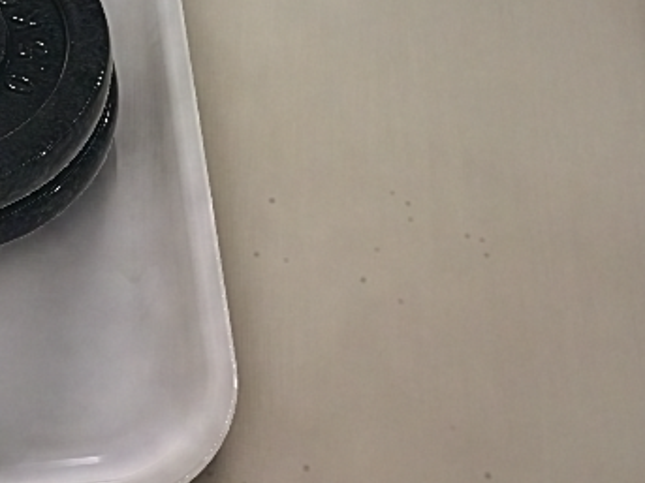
**Question:** How far away from the viewer does the spot at pixel <57, 79> sit?
**Answer:** Looks like 32.6 centimetres.

**Question:** Let me know whether the spot at pixel <346, 275> is farther from the camera than 48 centimetres. Yes or no?
**Answer:** No

**Question:** Give me the range from the camera to the spot at pixel <644, 252>.
**Answer:** Looks like 35.7 centimetres.

**Question:** Compute the norm of the vector from the spot at pixel <527, 382> to the spot at pixel <644, 252>.
**Answer:** That's roughly 5.3 centimetres.

**Question:** the depth at the spot at pixel <527, 382>?
**Answer:** Somewhere near 33.2 centimetres.

**Question:** Distance of the spot at pixel <307, 147> from the lens?
**Answer:** Roughly 36.2 centimetres from the viewpoint.

